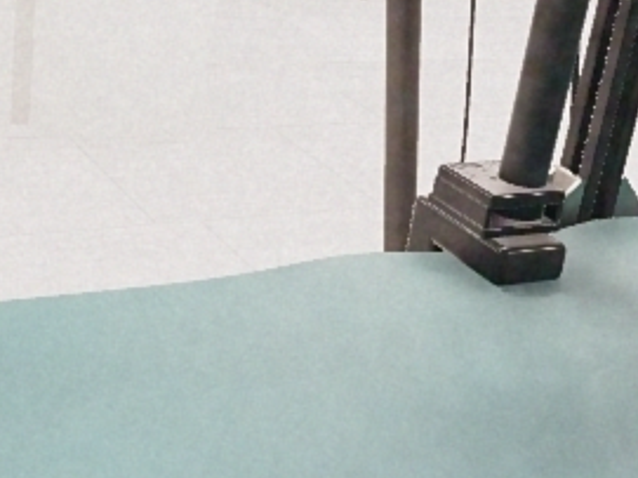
1. Identify the one closer to the camera: the point at column 229, row 349 or the point at column 530, row 175.
the point at column 229, row 349
2. Depth of the point at column 76, row 474 from the viewer? A rough figure will do.
roughly 35 cm
3. Any idea how far the point at column 83, row 420 is from the point at column 161, row 328? A rough figure will do.
roughly 7 cm
4. Camera-to-point at column 415, row 453 range? A rough figure will do.
roughly 38 cm
5. Work out whether the point at column 161, row 328 or the point at column 83, row 420 is the more distant one.
the point at column 161, row 328
6. What's the spatial distance between the point at column 76, row 474 and the point at column 415, row 453? A rough figure will do.
roughly 10 cm
7. Estimate, in the real 3D scene, the distance from the point at column 302, row 408 to the point at column 229, row 349. A rough figure will do.
roughly 4 cm
8. Please report the distance between the lens and the point at column 302, row 408. A rough figure will do.
roughly 40 cm
